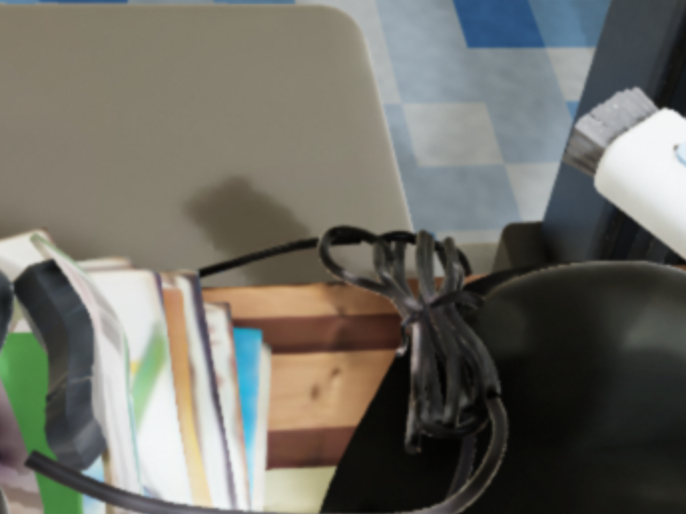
In this image, the spot at pixel column 377, row 132 is behind the bundled black cord at column 441, row 317 by roughly 369 millimeters.
Of the spot at pixel column 361, row 88 and the spot at pixel column 290, row 281, the one farther from the camera is the spot at pixel column 361, row 88.
The spot at pixel column 86, row 132 lies at roughly 687 millimeters from the camera.
